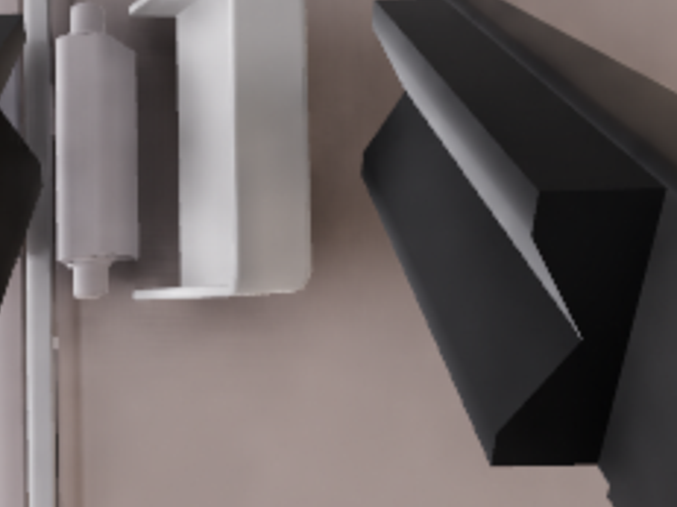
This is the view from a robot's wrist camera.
is the camera less than 10 centimetres away from the spot at (505, 95)
1. No 2. Yes
Answer: 2.
Based on this photo, what's the distance between the spot at (227, 312) and the spot at (590, 268)?
1. 8.4 centimetres 2. 13.4 centimetres
Answer: 1.
distance from camera to the spot at (215, 279)?
1. 7.8 centimetres 2. 19.3 centimetres 3. 12.3 centimetres
Answer: 3.
